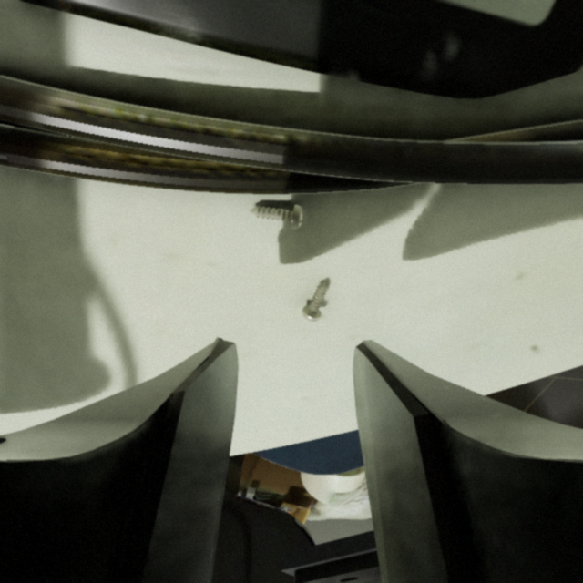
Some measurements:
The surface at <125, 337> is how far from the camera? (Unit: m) 0.167 meters, roughly.
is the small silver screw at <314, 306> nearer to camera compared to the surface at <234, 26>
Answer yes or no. no
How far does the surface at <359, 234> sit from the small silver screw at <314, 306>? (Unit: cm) About 2.9 centimeters, straight-line.
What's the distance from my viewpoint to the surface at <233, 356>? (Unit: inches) Somewhere near 4.6 inches.
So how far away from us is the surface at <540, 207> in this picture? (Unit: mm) Maybe 131 millimeters.
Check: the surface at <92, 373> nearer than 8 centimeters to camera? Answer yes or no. no
